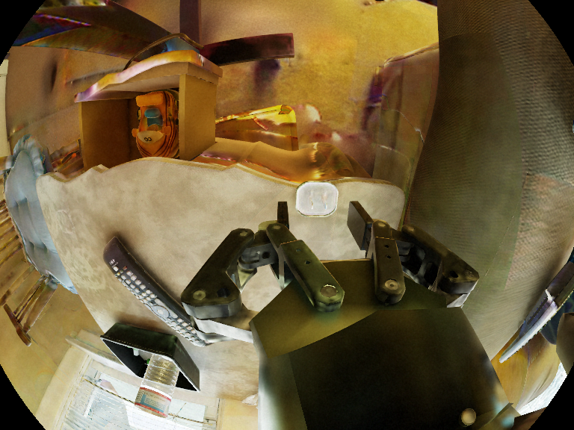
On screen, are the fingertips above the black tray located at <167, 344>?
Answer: yes
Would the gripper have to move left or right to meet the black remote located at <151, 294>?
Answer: left
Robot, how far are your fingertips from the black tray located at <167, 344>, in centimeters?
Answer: 33.1 centimetres
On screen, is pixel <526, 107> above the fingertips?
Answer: yes
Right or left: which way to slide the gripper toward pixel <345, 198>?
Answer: right
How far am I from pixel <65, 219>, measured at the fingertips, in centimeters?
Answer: 35.5 centimetres
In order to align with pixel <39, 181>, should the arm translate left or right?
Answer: left
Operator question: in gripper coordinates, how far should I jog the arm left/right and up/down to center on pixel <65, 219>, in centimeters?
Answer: left: 35.1 centimetres and down: 2.6 centimetres
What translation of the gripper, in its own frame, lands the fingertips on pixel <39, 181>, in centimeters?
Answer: left: 40.0 centimetres, up: 3.7 centimetres and forward: 4.7 centimetres
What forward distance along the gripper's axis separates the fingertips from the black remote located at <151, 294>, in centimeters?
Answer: 1.6 centimetres
